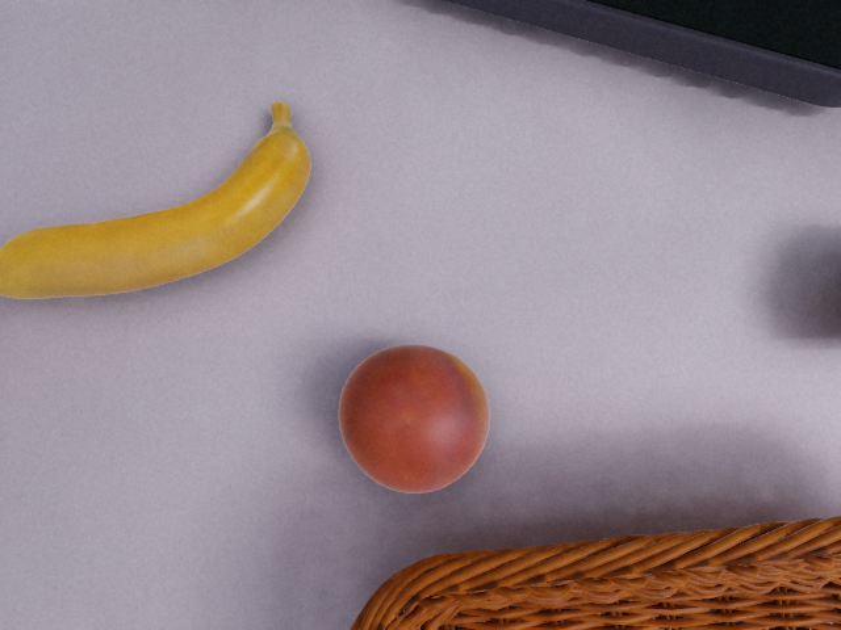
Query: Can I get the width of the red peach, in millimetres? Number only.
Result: 63
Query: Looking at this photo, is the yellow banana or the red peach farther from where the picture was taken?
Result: yellow banana
